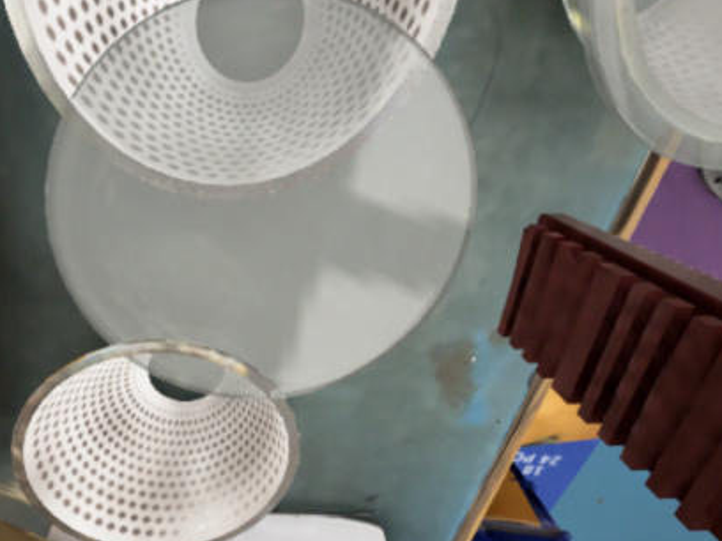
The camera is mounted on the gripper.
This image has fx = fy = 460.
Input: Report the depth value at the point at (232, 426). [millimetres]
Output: approximately 149 millimeters
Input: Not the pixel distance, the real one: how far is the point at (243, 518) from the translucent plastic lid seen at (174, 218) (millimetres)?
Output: approximately 93 millimeters
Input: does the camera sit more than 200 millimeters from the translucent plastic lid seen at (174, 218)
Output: no
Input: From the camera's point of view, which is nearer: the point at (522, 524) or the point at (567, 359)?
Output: the point at (567, 359)
